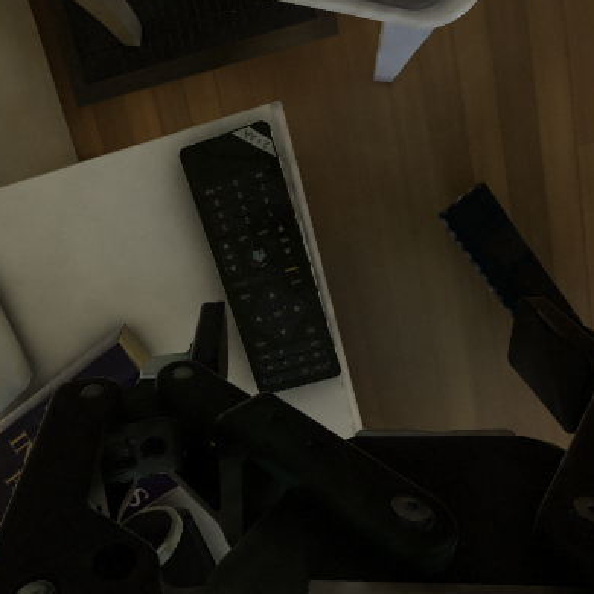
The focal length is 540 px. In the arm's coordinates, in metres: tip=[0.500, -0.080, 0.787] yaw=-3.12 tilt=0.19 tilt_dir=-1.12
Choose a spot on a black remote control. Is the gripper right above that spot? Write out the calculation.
Black remote control: pixel (274, 352)
Spot straight below the gripper: (312, 188)
Gap right in the image ≈ -0.035 m
Gap up in the image ≈ -0.067 m
Image right, in the arm's axes = (cos(yaw), sin(yaw)) = (cos(-3.12), sin(-3.12)) = (-1.000, -0.022)
Image up, in the arm's axes = (-sin(yaw), cos(yaw)) = (0.022, -1.000)
Move = gap right · image right + gap up · image up = -0.035 · (-1.000, -0.022) + (-0.067) · (0.022, -1.000) = (0.034, 0.068) m
New position = tip + move = (0.500, -0.080) + (0.034, 0.068) = (0.534, -0.012) m
Length of the move = √(0.034² + 0.068²) = 0.076 m
Lined up (within 0.02 m)? 0.076 ≥ 0.02, so no
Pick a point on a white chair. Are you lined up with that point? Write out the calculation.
White chair: pixel (404, 23)
Spot straight below the gripper: (312, 188)
Gap right in the image ≈ 0.065 m
Gap up in the image ≈ 0.156 m
Image right, in the arm's axes = (cos(yaw), sin(yaw)) = (cos(-3.12), sin(-3.12)) = (-1.000, -0.022)
Image up, in the arm's axes = (-sin(yaw), cos(yaw)) = (0.022, -1.000)
Move = gap right · image right + gap up · image up = 0.065 · (-1.000, -0.022) + 0.156 · (0.022, -1.000) = (-0.062, -0.157) m
New position = tip + move = (0.500, -0.080) + (-0.062, -0.157) = (0.438, -0.237) m
Length of the move = √((-0.062)² + (-0.157)²) = 0.169 m
Lined up (within 0.02 m)? 0.169 ≥ 0.02, so no
